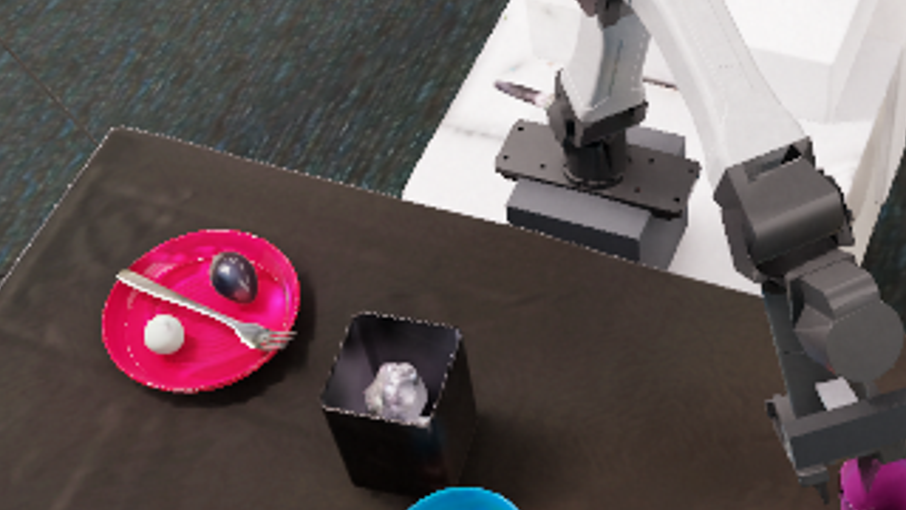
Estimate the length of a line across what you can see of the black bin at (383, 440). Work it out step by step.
Actual size ≈ 15.4 cm
Edges: (385, 492), (413, 320)
Apparent size = sqrt((413 - 385)^2 + (492 - 320)^2) = 174 px
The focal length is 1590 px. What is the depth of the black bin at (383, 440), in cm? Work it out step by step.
Depth = focal length * actual size / apparent size = 1590 * 15.4 / 174 = 140.7 cm
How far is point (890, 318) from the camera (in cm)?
105.5
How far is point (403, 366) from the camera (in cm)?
137.3
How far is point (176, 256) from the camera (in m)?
1.54
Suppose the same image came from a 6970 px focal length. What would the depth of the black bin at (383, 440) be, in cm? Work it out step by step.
Depth = focal length * actual size / apparent size = 6970 * 15.4 / 174 = 616.9 cm
